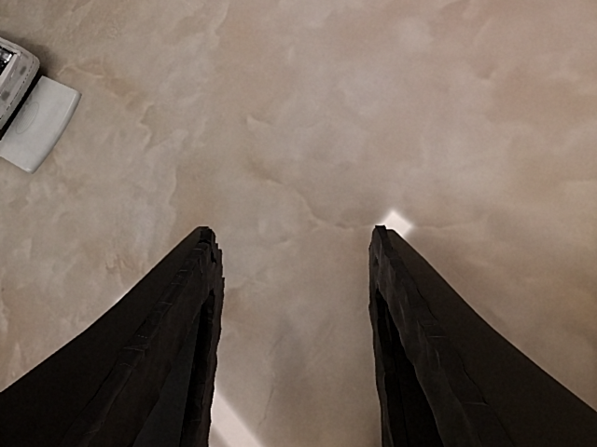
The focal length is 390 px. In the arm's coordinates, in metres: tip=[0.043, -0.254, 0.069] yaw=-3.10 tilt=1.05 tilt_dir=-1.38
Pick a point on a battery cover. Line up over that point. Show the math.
Battery cover: pixel (54, 102)
Going straight down, the gripper lands at: (336, 275)
Gap right in the image ≈ -0.145 m
Gap up in the image ≈ 0.094 m
Image right, in the arm's axes = (cos(yaw), sin(yaw)) = (cos(-3.10), sin(-3.10)) = (-0.999, -0.042)
Image up, in the arm's axes = (-sin(yaw), cos(yaw)) = (0.042, -0.999)
Move = gap right · image right + gap up · image up = -0.145 · (-0.999, -0.042) + 0.094 · (0.042, -0.999) = (0.149, -0.088) m
Target = tip + move = (0.043, -0.254) + (0.149, -0.088) = (0.192, -0.342) m
Distance to move = √(0.149² + (-0.088)²) = 0.173 m
Already lined up (within 0.02 m)? 0.173 ≥ 0.02, so no
